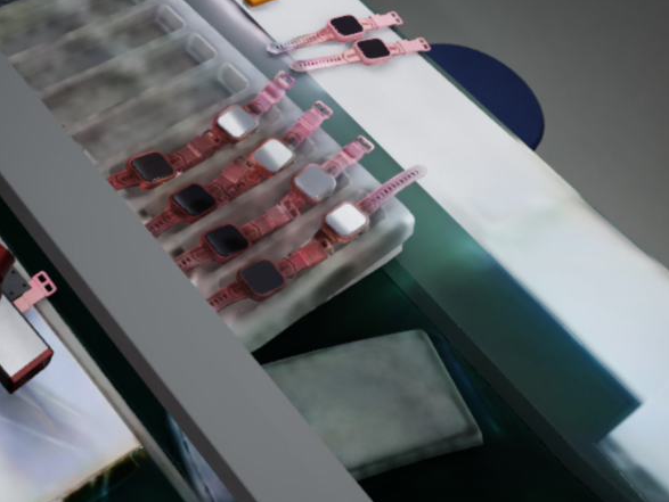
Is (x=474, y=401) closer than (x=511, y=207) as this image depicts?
Yes

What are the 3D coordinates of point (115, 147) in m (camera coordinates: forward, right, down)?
(1.161, -0.256, -0.121)

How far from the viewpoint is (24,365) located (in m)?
0.833

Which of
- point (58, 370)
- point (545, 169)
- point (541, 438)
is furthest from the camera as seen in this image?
point (545, 169)

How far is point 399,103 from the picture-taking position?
1403 millimetres

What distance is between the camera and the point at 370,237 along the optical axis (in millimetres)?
1161

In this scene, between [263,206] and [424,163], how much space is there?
0.907ft

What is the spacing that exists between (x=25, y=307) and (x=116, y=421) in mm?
153

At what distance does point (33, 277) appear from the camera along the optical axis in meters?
1.035

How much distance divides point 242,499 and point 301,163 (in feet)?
2.567

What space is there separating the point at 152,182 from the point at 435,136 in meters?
0.446

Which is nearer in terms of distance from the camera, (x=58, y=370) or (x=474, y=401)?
(x=58, y=370)

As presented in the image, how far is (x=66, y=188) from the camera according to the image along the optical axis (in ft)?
1.662

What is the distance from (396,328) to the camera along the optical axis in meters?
1.162

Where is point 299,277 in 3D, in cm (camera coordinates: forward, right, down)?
(112.7, -4.0, 3.0)

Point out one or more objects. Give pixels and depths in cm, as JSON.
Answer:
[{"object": "grey strip", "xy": [41, 304], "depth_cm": 103.8}, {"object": "pink watch", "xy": [279, 159], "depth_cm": 119.7}]

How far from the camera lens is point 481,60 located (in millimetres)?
2027

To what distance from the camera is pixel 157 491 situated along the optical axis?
3.194ft
